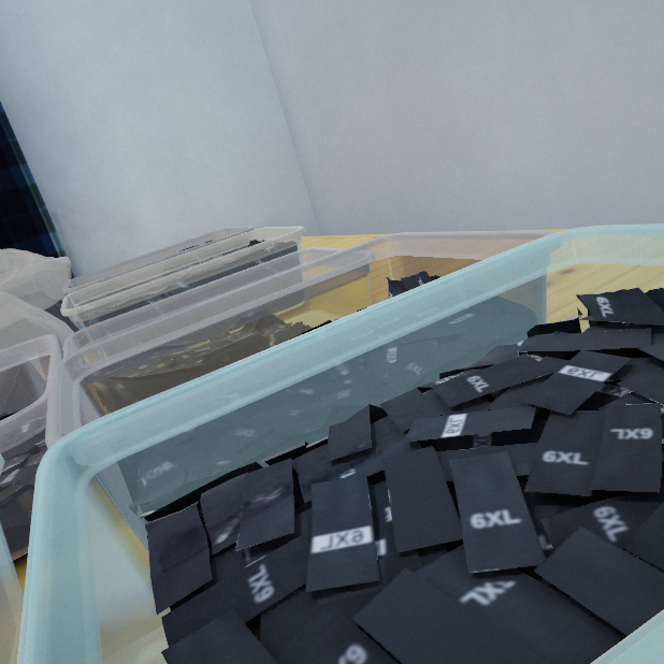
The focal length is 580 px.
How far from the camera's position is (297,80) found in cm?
72.6

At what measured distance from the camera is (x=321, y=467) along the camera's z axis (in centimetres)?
13.2

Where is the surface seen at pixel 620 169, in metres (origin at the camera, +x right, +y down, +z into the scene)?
(0.193, -0.109, 0.386)

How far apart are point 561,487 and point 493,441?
2.7 cm

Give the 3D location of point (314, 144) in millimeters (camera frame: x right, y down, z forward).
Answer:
(-23, -245, 753)

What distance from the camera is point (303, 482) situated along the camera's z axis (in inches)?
5.05

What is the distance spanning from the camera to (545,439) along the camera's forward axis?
116 millimetres

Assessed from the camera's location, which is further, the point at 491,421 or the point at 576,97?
the point at 576,97

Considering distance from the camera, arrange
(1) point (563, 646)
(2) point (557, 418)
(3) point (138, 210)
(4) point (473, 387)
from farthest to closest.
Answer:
(3) point (138, 210) → (4) point (473, 387) → (2) point (557, 418) → (1) point (563, 646)

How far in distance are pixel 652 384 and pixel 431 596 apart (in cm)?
7.3

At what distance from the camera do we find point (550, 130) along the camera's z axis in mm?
423

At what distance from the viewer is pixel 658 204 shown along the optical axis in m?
0.373

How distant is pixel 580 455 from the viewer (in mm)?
108

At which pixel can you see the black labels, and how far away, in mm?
(198, 535), 120 mm

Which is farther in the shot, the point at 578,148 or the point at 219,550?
the point at 578,148

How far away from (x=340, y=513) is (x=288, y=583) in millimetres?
18

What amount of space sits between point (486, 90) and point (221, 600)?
0.457 metres

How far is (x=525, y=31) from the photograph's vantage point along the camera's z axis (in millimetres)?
409

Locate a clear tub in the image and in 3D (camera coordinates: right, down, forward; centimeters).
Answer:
[130,298], at (-12.2, -2.0, 34.9)
